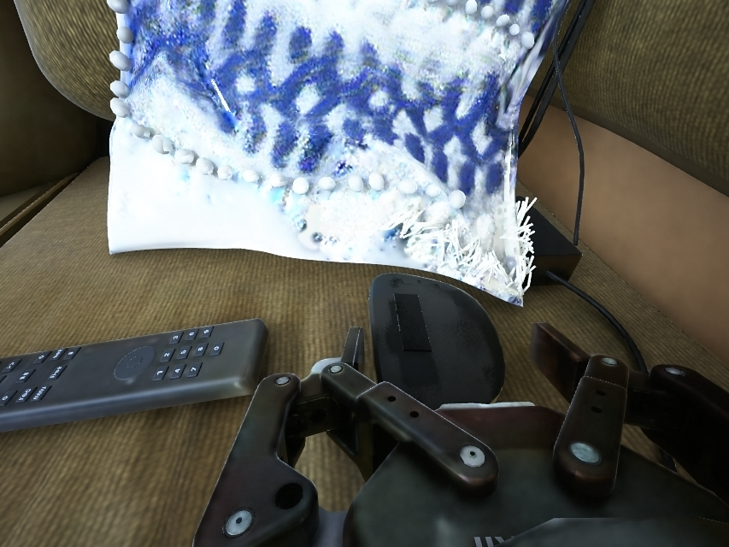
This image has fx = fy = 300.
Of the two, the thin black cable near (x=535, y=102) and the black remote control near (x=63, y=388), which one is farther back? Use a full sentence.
Comparing the thin black cable near (x=535, y=102) with the black remote control near (x=63, y=388), the object at greater depth is the thin black cable.

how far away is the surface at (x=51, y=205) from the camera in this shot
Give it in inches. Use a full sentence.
Relative to the camera, the surface at (x=51, y=205) sits at a depth of 15.4 inches.

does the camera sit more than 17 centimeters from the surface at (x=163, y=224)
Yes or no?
Yes

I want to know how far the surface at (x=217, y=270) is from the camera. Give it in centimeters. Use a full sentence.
From the lens, the surface at (x=217, y=270) is about 26.6 centimeters away.

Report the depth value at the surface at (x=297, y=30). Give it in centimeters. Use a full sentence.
The surface at (x=297, y=30) has a depth from the camera of 19.6 centimeters.

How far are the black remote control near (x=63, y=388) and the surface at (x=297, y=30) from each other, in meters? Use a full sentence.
Between the black remote control near (x=63, y=388) and the surface at (x=297, y=30), the distance is 0.250 meters.

